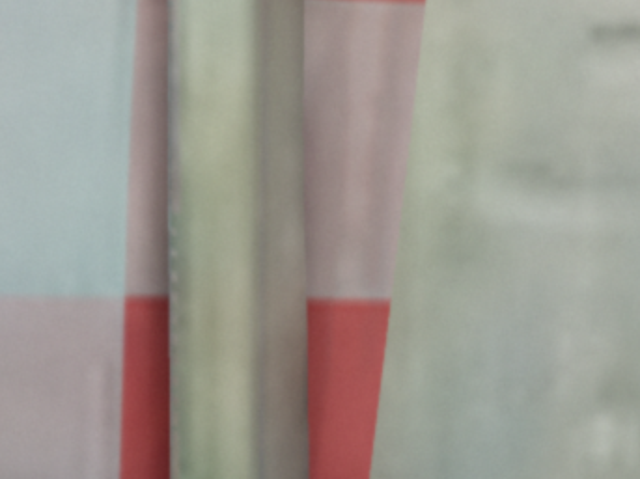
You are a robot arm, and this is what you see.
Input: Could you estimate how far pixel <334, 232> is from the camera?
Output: 8.9 inches
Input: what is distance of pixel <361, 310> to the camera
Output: 9.1 inches
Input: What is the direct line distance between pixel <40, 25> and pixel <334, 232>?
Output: 1.9 inches
